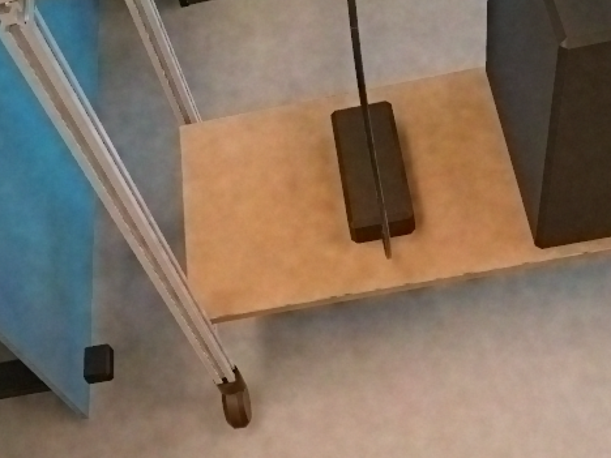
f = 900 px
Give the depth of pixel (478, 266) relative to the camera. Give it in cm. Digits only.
81.2

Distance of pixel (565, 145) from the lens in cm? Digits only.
68.3

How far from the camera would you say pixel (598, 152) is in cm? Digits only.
69.4

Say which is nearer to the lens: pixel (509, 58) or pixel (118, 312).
pixel (509, 58)

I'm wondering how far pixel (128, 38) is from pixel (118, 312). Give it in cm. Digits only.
44.0

